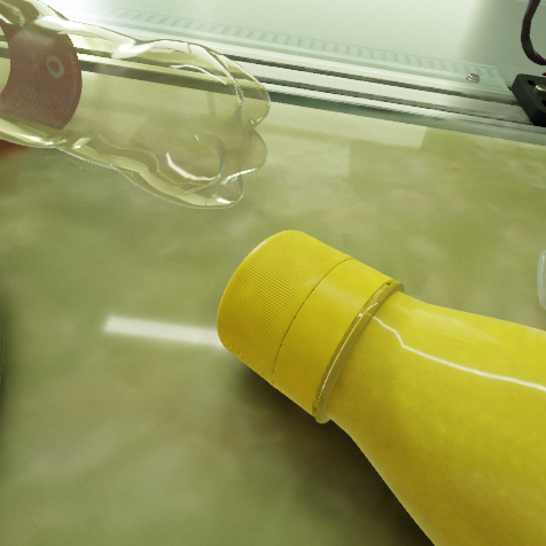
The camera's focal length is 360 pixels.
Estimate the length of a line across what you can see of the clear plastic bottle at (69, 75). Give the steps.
Actual span ≈ 5.2 cm
Opposite edges: (46, 147), (87, 23)
Span in pixels = sqrt((87 - 46)^2 + (147 - 23)^2) = 131 px
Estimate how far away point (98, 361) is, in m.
0.11
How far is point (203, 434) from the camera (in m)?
0.10
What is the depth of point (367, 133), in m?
0.22
